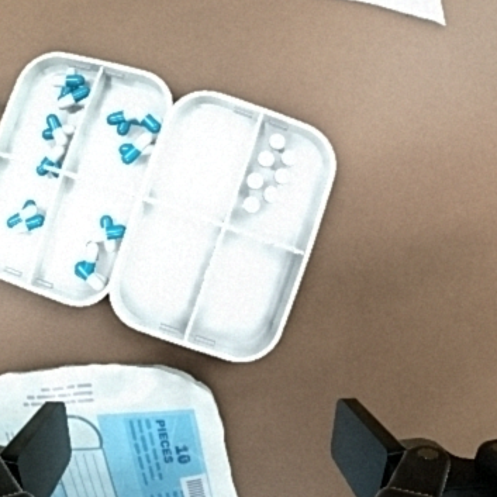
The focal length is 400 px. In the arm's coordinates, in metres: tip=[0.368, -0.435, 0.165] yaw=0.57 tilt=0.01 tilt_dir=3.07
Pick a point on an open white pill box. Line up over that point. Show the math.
Open white pill box: at (107, 178)
Spot straight below the gripper: (200, 361)
Error right in the picture ≈ -0.042 m
Error up in the picture ≈ 0.089 m
Picture right, in the arm's axes = (cos(yaw), sin(yaw)) = (cos(0.57), sin(0.57)) = (0.842, 0.540)
Picture up, in the arm's axes = (-sin(yaw), cos(yaw)) = (-0.540, 0.842)
Move = error right × picture right + error up × picture up = -0.042 × (0.842, 0.540) + 0.089 × (-0.540, 0.842) = (-0.083, 0.052) m
Goal = tip + move = (0.368, -0.435) + (-0.083, 0.052) = (0.285, -0.383) m
Distance to move = √((-0.083)² + 0.052²) = 0.098 m
Lined up before the move (within 0.02 m)? 0.098 ≥ 0.02, so no
